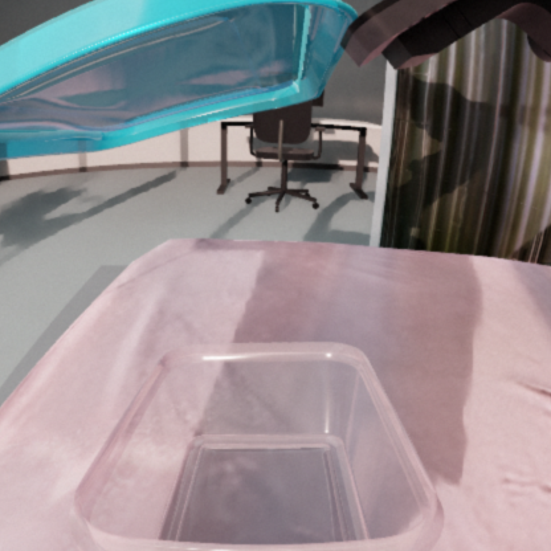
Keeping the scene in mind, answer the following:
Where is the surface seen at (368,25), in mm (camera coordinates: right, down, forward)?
(17, -45, 63)

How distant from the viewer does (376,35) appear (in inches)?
2.49

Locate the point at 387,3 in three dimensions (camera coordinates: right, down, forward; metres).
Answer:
(0.020, -0.049, 0.060)

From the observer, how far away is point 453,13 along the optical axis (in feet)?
0.208

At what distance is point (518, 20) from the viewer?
0.071m

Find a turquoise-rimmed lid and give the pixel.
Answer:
(159,69)

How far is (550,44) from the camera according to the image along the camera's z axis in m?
0.071

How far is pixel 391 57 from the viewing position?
76 mm

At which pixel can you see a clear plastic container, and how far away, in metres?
(296, 514), 0.150 metres

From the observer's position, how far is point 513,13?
0.227ft

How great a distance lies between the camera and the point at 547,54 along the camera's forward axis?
0.076m

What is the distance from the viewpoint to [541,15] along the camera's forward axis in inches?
2.50
